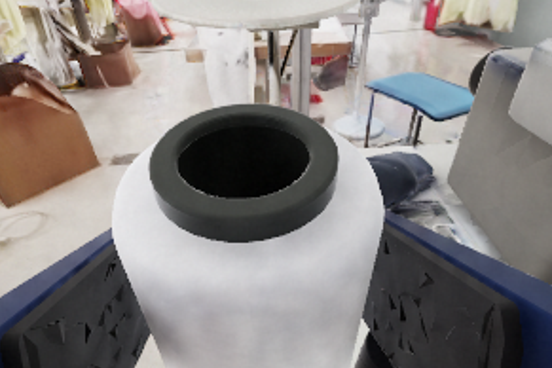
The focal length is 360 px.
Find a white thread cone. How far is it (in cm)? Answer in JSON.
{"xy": [200, 232], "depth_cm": 4.7}
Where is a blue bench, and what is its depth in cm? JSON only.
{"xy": [423, 86], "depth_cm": 172.9}
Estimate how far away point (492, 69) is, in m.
0.413
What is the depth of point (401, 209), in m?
0.476
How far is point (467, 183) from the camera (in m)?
0.473
